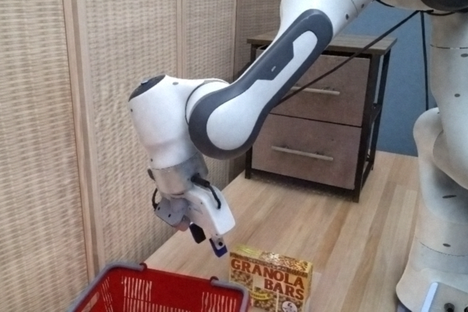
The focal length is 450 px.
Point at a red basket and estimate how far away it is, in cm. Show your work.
Position in the image: (169, 286)
Opposite edges: (88, 286), (244, 286)
Size in the image = 244 - 88 = 156 px
Physical size ≈ 27.1 cm
Distance from the camera = focal length × physical size / size in the image = 450 × 27.1 / 156 = 78.2 cm
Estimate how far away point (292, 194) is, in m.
1.434
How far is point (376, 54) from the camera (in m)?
1.230
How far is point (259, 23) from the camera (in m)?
1.616
